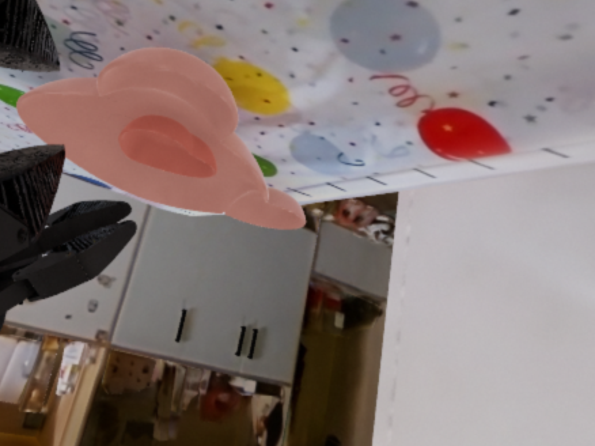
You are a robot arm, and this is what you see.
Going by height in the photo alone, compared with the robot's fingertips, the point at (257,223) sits lower.
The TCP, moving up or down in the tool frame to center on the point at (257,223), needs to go 102 mm down.
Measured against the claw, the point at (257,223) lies right.
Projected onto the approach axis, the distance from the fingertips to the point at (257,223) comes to 201 mm.
